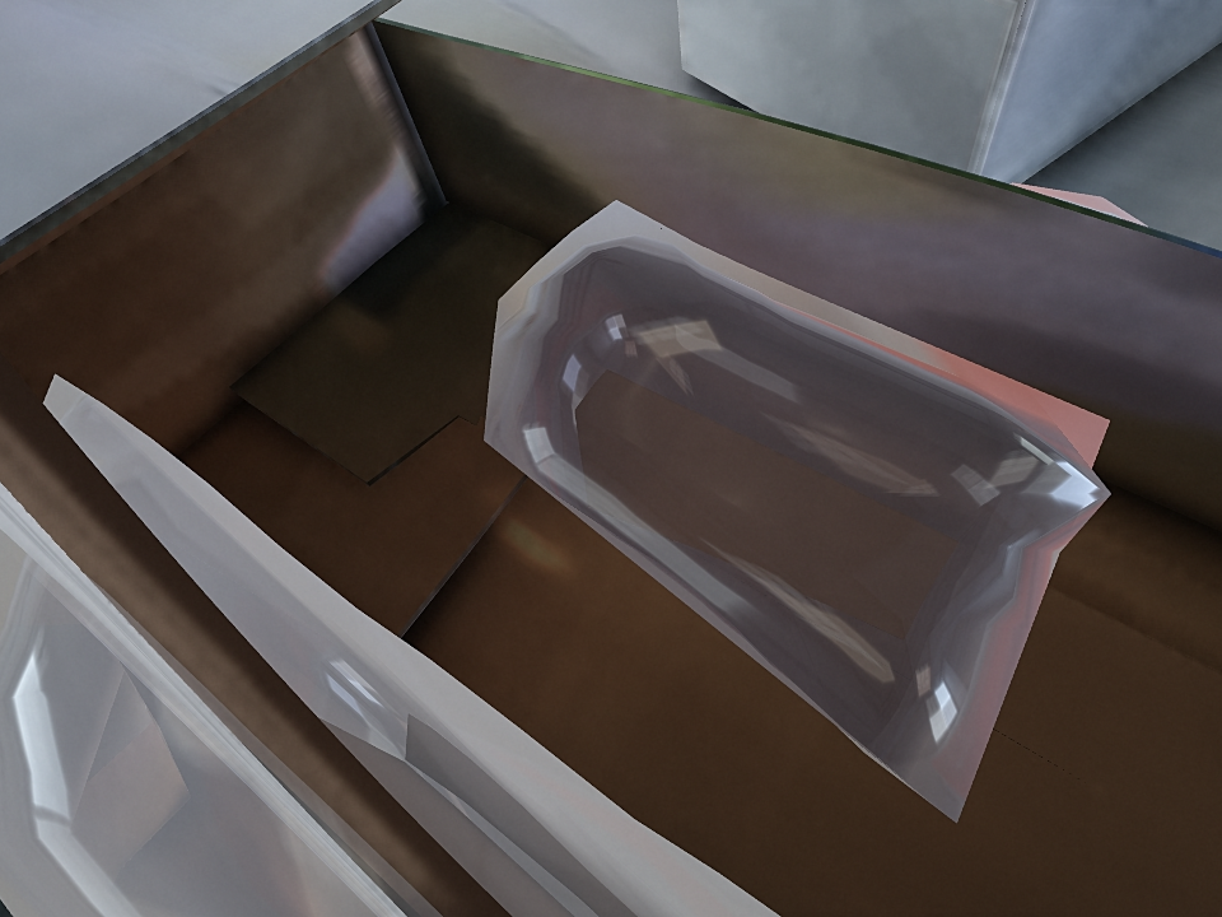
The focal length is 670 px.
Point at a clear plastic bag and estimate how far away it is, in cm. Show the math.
Pixel: (759, 451)
Endpoints: (491, 367), (1033, 621)
Size in the image = √((1033 - 491)² + (621 - 367)²) = 599 px
Actual size ≈ 7.1 cm
Depth = focal length × actual size / size in the image = 670 × 7.1 / 599 = 7.9 cm
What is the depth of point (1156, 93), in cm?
16.5
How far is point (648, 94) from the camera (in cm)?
9.8
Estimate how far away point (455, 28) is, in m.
0.21
